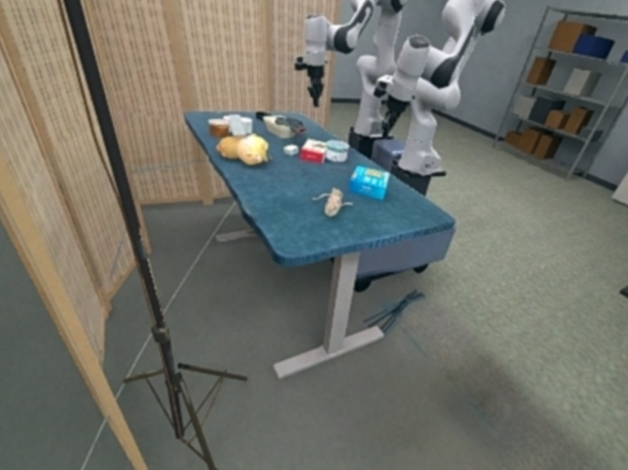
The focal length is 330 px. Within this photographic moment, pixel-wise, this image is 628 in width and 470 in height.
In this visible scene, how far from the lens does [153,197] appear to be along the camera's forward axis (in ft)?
8.078

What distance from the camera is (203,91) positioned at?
220.1cm

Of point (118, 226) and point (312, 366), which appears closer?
point (312, 366)

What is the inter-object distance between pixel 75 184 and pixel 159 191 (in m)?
1.025

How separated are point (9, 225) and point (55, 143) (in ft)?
1.942

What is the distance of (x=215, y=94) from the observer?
2.244 meters

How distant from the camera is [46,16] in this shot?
4.103 feet

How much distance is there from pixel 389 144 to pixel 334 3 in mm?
1191

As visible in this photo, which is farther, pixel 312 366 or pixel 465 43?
pixel 312 366

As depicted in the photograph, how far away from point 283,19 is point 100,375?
2.254 meters

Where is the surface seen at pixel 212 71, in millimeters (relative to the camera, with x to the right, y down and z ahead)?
(-580, -988, 2166)

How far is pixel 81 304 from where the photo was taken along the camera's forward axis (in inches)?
52.37

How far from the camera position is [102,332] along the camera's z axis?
151.8 cm

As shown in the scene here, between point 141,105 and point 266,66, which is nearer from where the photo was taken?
point 141,105

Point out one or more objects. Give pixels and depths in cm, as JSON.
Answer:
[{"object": "light stand", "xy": [109, 140], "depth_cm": 60.0}, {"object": "blue cookie box", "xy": [365, 181], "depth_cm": 126.5}, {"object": "yellow plush pig", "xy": [252, 146], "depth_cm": 136.5}]

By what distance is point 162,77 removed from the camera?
2.078 m

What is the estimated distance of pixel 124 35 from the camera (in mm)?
1927

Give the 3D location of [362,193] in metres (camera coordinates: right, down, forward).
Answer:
(0.202, -0.158, 1.275)
